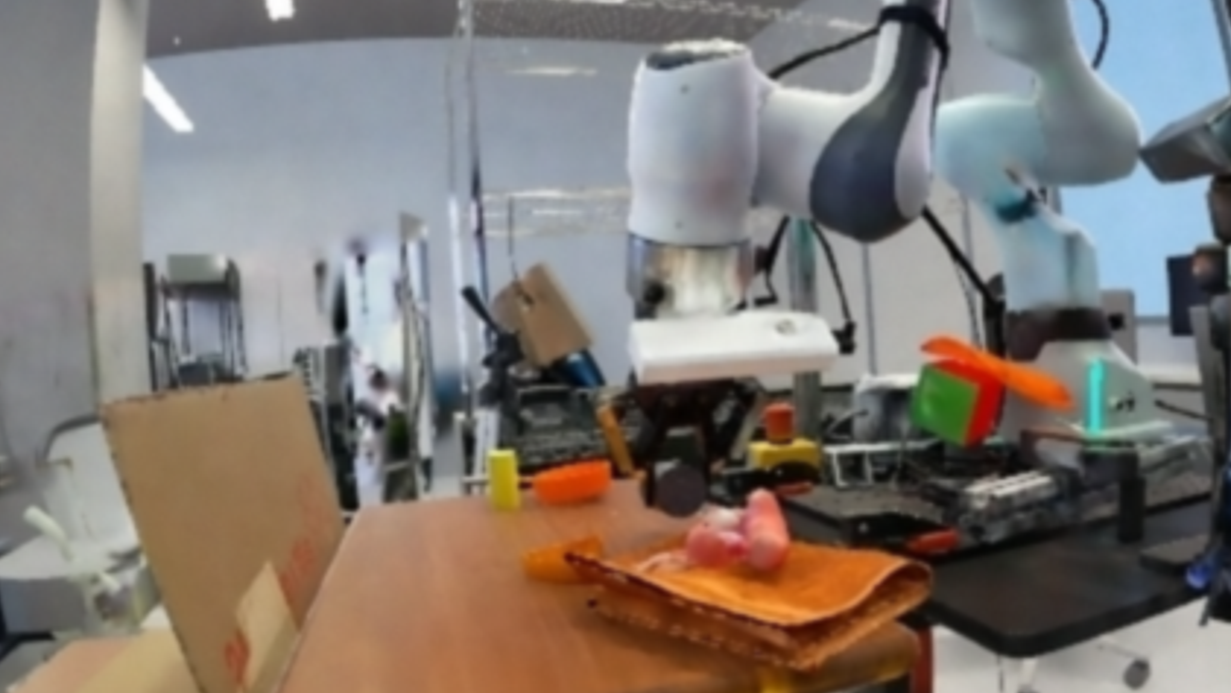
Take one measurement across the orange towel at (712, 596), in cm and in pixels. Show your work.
Real size: about 18.7 cm
Edges: (584, 580), (894, 619)
Size in the image = sqrt((894 - 584)^2 + (619 - 580)^2) = 312 px
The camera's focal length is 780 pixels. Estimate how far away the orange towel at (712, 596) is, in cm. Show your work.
Distance = focal length * real size / size in the image = 780 * 18.7 / 312 = 46.8 cm
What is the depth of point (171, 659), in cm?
72.7
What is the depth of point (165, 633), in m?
0.81
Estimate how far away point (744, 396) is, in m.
0.59
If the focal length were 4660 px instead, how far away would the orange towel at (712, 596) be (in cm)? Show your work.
Distance = focal length * real size / size in the image = 4660 * 18.7 / 312 = 279.3 cm
